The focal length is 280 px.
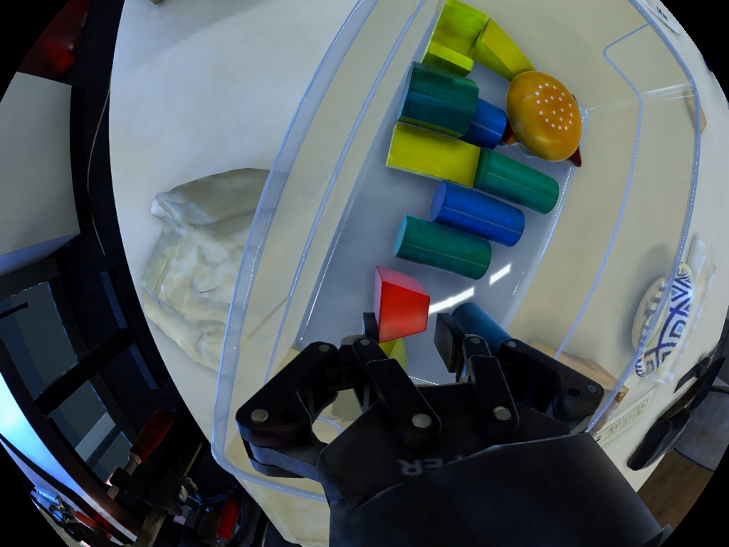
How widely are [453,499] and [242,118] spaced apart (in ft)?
0.734

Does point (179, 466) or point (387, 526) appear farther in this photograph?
point (179, 466)

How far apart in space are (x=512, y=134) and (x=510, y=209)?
57 millimetres

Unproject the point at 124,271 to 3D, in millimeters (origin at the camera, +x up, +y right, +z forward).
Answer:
(8, -1106, 940)

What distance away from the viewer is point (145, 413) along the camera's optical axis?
3.831 feet

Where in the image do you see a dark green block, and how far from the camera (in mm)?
(438, 90), 128 mm

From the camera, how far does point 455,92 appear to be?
0.420ft

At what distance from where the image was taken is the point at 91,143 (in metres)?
0.765

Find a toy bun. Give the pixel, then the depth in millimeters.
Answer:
(544, 97), 133 millimeters

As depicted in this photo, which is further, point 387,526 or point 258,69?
point 258,69

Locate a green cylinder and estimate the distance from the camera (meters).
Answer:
[515, 178], 0.151 meters

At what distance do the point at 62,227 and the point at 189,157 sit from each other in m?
1.280

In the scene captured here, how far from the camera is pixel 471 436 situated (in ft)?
0.223

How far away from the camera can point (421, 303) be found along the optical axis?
0.160m

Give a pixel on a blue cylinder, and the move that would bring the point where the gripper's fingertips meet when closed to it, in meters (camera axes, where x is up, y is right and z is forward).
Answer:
[453,204], offset (0.073, 0.027, -0.016)

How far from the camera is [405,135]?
157 millimetres

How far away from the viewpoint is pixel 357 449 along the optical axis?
0.066m

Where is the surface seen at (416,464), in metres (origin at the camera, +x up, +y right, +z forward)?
(-0.050, 0.014, 0.060)

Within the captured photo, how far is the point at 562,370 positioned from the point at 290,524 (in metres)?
0.443

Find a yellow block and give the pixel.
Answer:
(412, 152)

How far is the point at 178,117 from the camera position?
16.1 cm

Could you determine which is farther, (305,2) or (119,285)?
(119,285)
